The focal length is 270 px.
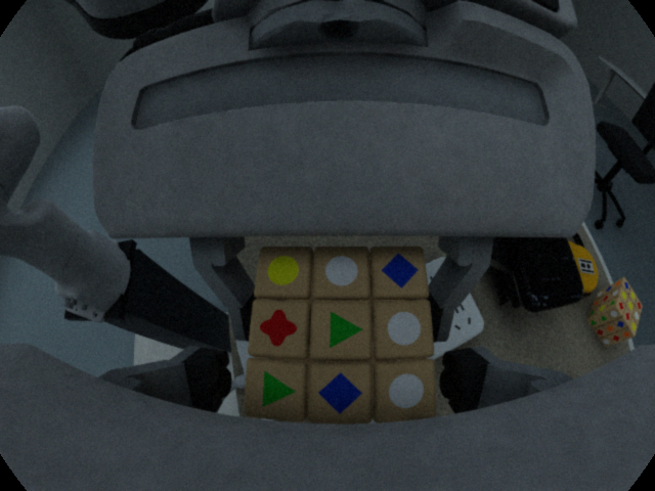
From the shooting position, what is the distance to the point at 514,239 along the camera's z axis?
8.35 inches

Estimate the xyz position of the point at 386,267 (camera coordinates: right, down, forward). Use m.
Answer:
(0.019, 0.007, 0.085)

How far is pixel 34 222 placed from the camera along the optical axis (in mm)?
213

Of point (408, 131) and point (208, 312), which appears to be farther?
point (208, 312)

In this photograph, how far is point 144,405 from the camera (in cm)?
3.4

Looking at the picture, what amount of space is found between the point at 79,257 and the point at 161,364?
0.436 m

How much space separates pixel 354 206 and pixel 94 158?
0.101 metres

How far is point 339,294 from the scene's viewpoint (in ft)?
0.268

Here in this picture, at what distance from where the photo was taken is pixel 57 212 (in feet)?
0.873

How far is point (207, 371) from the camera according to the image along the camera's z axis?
0.069 meters

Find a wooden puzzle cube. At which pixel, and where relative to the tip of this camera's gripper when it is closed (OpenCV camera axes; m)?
[613, 314], offset (0.329, 0.035, 0.087)

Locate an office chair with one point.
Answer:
[604,130]

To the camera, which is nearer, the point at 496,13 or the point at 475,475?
the point at 475,475

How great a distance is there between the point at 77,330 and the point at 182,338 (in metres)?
1.104

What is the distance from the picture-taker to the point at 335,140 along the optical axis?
0.069 meters

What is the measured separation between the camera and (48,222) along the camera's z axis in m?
0.241

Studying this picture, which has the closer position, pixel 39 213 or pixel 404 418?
pixel 404 418

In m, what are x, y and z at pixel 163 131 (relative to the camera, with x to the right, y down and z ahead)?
(-0.053, -0.037, 0.070)
